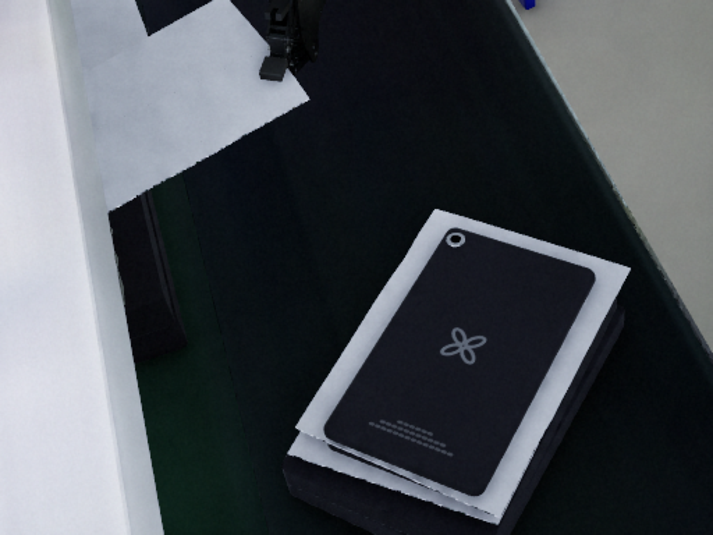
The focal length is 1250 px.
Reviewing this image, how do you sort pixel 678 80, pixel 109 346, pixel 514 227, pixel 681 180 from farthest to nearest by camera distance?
pixel 678 80 > pixel 681 180 > pixel 514 227 > pixel 109 346

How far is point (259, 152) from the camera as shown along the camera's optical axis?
3.808 ft

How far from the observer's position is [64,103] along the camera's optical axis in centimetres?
51.1

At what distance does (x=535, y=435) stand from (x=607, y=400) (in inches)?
4.50

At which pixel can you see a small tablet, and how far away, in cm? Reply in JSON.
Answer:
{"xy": [461, 414], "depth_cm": 85.3}

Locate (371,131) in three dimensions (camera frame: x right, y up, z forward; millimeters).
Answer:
(14, 126, 1160)

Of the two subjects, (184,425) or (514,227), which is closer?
(184,425)

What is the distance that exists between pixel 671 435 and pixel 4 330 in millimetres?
600

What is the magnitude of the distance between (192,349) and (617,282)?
1.150ft

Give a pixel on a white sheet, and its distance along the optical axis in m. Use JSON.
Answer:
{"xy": [589, 322], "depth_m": 0.902}

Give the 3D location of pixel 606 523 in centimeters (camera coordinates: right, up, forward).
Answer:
(17.4, -17.8, 87.2)

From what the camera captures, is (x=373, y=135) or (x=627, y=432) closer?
(x=627, y=432)

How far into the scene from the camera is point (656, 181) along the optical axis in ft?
6.854

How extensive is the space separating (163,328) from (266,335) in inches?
3.27

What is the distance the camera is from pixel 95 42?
1201 millimetres

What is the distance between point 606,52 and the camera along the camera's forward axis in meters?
2.313

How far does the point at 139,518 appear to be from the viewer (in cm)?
39.7

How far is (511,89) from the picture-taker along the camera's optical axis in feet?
3.851

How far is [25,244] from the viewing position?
460mm
